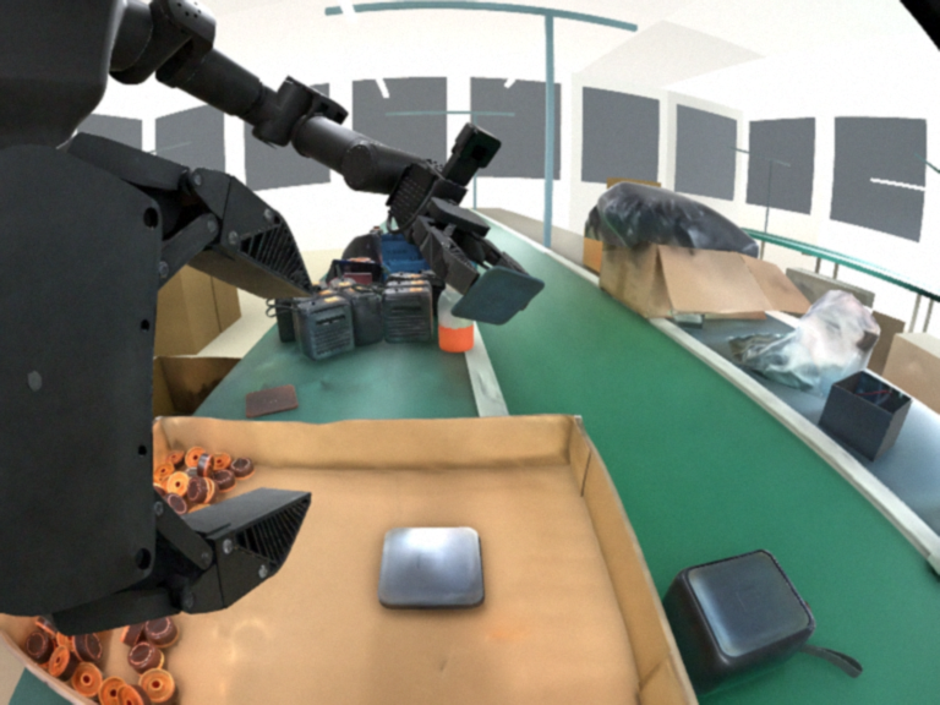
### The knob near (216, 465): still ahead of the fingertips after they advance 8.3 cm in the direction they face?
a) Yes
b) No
a

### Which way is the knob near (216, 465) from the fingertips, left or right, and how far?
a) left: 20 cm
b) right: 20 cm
a

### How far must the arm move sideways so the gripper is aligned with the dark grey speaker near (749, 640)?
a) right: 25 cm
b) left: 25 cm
a

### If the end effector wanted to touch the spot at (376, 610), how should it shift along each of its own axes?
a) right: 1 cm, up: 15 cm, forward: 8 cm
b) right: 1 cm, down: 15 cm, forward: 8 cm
b

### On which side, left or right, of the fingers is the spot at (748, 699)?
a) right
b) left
a

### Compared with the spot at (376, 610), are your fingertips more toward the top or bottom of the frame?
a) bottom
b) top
b

